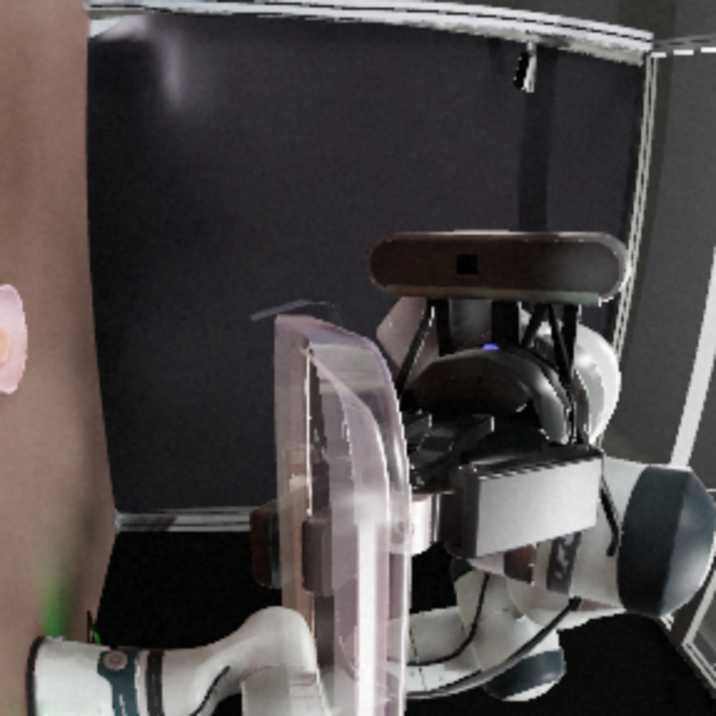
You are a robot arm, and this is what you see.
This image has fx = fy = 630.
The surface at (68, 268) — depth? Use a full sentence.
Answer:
The estimated depth of the surface at (68, 268) from the camera is 101.4 cm.
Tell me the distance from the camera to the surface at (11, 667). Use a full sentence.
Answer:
The surface at (11, 667) sits 62.9 cm from the camera.
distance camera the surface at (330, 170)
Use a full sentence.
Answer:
The z-distance from the camera to the surface at (330, 170) is 123.4 cm.
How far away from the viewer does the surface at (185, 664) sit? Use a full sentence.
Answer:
The camera is separated from the surface at (185, 664) by 74.3 cm.
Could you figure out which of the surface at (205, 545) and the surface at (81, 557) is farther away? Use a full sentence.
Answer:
For the surface at (205, 545) versus the surface at (81, 557), the deeper object is the surface at (205, 545).
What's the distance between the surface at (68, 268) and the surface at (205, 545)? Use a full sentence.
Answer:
The actual distance between the surface at (68, 268) and the surface at (205, 545) is close to 71.4 cm.
